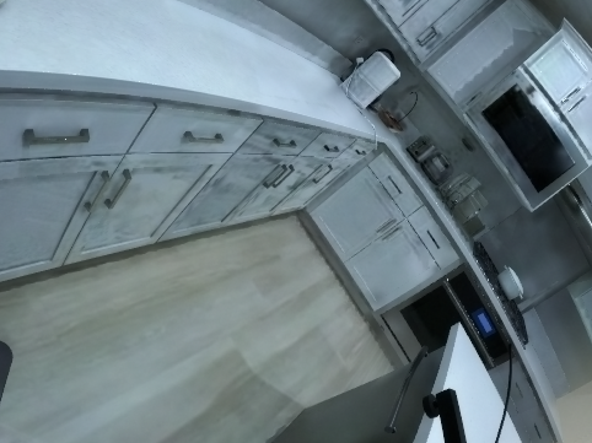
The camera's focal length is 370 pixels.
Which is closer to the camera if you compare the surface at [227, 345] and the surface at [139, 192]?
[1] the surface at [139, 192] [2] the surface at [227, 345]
[1]
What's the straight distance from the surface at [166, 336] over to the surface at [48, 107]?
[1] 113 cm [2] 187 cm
[1]
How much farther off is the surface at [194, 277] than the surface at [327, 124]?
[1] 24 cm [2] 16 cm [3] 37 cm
[1]
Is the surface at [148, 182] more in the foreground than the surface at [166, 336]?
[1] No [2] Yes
[2]
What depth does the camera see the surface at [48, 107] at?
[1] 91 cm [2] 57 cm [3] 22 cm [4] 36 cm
[2]
